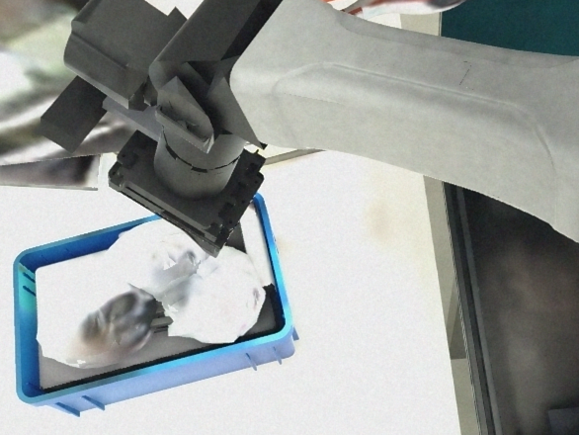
i need the depth for pixel (544, 66)
A: 124 mm B: 281 mm C: 187 mm D: 83 mm
B

i need the depth for pixel (191, 231)
A: 206 mm B: 532 mm C: 331 mm D: 855 mm
B

i need the depth for pixel (437, 115)
A: 538 mm B: 287 mm
B

i need the depth for pixel (164, 154)
A: 744 mm B: 1156 mm C: 479 mm
C

